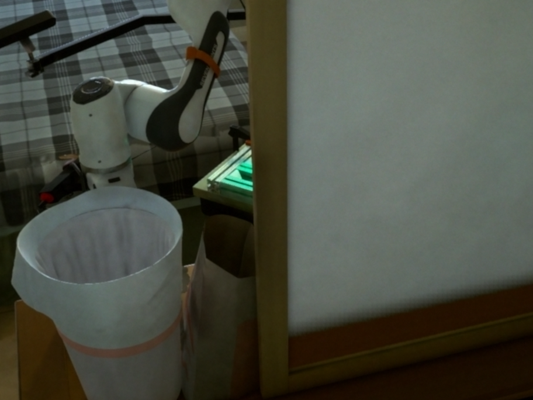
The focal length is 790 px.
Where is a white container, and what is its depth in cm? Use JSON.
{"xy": [132, 351], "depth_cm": 117.5}
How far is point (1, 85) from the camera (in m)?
2.979
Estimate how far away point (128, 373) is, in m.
1.204
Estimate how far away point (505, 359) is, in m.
1.367
